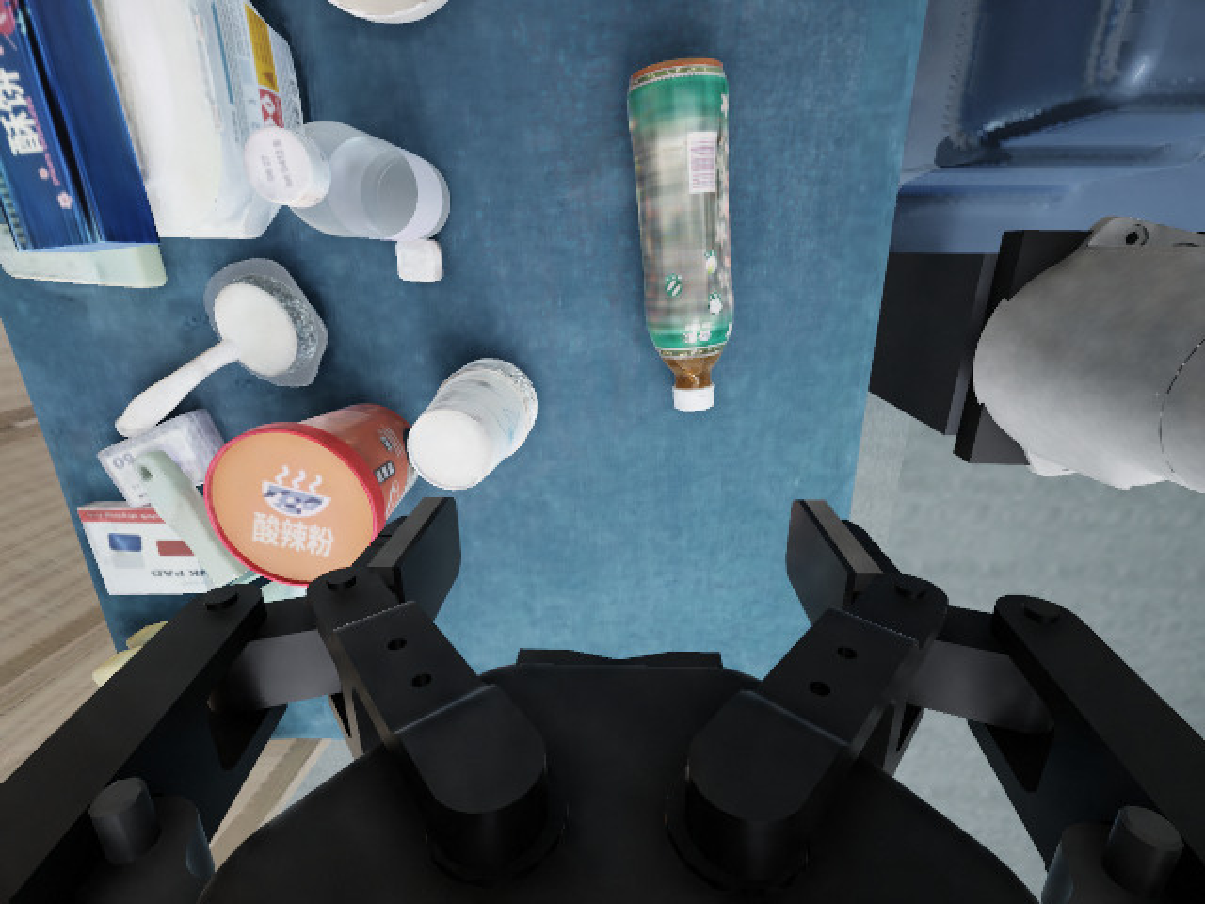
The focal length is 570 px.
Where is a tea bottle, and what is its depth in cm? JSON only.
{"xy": [678, 243], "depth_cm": 36.8}
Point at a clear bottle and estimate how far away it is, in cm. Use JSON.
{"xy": [405, 200], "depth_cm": 33.7}
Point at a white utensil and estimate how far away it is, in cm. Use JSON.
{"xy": [266, 330], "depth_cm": 42.0}
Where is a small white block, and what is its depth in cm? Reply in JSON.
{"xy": [424, 255], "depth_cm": 40.8}
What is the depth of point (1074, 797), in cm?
7.4
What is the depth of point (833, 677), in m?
0.07
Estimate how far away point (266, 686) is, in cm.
9.9
